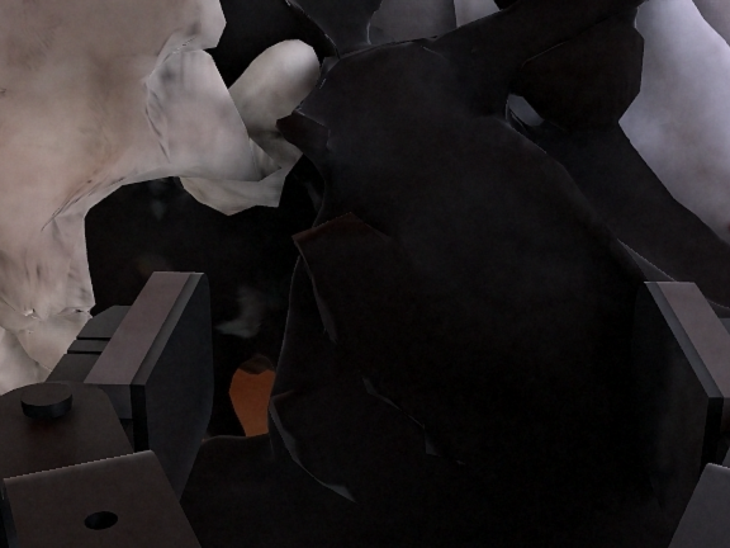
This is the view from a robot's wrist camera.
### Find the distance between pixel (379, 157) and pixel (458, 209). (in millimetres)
~15 mm

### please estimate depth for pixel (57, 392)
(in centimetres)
11.3 cm.

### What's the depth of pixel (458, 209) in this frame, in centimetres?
I'd say 16.5 cm.

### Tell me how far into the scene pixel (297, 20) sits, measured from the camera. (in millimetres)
It's roughly 186 mm from the lens.

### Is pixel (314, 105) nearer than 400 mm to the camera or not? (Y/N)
Y

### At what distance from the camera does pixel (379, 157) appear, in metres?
Depth: 0.169 m.

